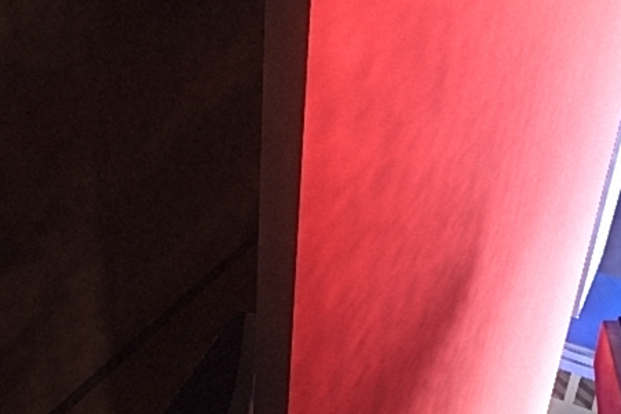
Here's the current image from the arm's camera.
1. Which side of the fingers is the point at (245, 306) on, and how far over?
3.4 cm to the left
